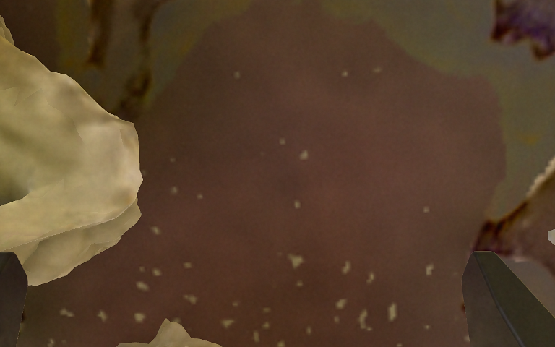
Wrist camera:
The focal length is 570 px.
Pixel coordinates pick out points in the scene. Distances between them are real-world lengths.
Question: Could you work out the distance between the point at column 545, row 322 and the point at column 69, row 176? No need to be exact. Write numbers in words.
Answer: ten centimetres

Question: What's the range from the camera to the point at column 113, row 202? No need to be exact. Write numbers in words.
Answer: thirteen centimetres

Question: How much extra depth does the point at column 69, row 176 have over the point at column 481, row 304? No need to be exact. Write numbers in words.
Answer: three centimetres

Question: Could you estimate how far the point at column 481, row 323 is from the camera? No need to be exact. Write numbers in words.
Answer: ten centimetres

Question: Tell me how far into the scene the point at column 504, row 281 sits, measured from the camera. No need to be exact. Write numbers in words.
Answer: ten centimetres

